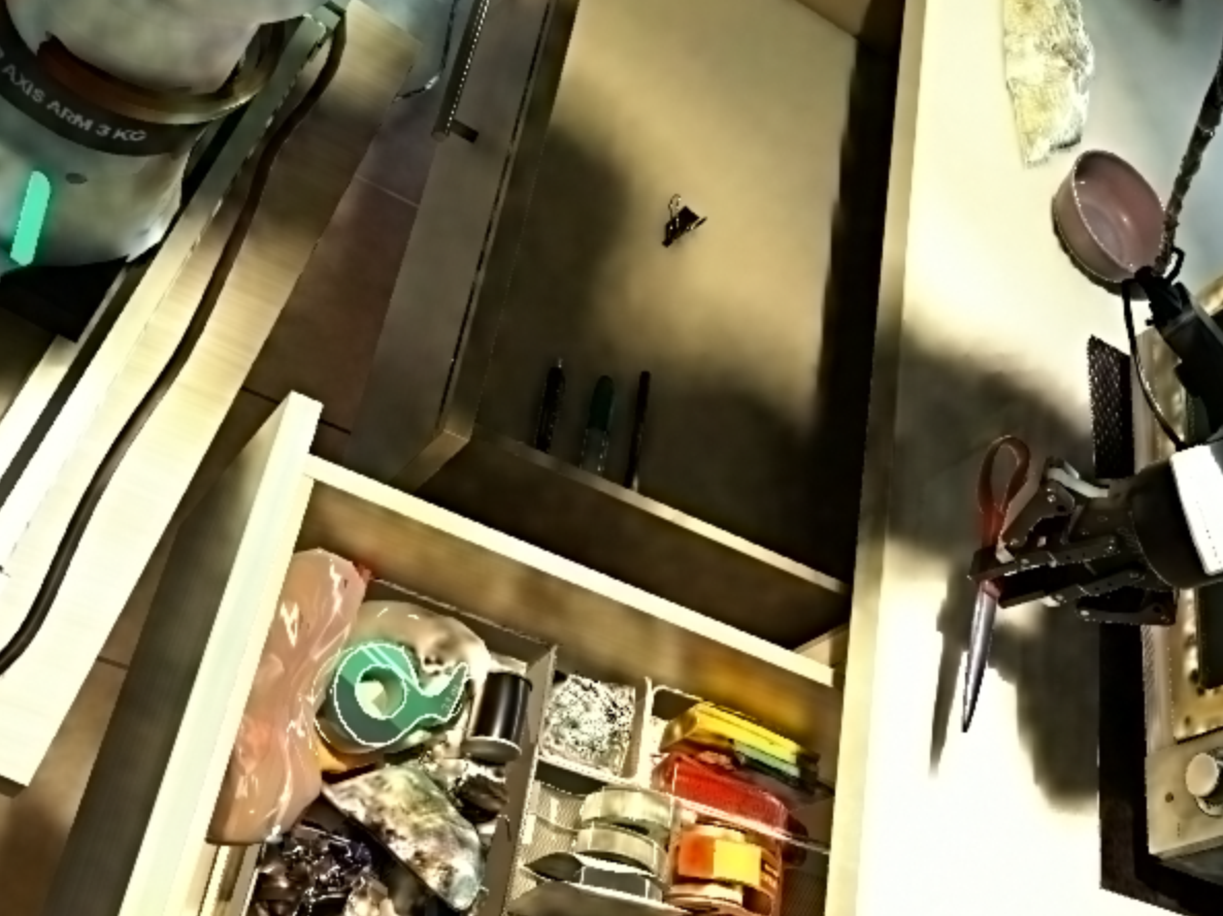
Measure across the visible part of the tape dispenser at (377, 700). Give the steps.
True size: about 7.7 cm
Opposite edges: (323, 685), (447, 720)
Apparent size = sqrt((447 - 323)^2 + (720 - 685)^2) = 129 px
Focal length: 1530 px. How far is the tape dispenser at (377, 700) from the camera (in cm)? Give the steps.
Depth = focal length * true size / apparent size = 1530 * 7.7 / 129 = 91.3 cm
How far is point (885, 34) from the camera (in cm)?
156.3
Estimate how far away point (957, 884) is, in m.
0.922
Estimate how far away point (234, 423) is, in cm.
177.9
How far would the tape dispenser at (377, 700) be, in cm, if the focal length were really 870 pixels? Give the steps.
Depth = focal length * true size / apparent size = 870 * 7.7 / 129 = 51.9 cm
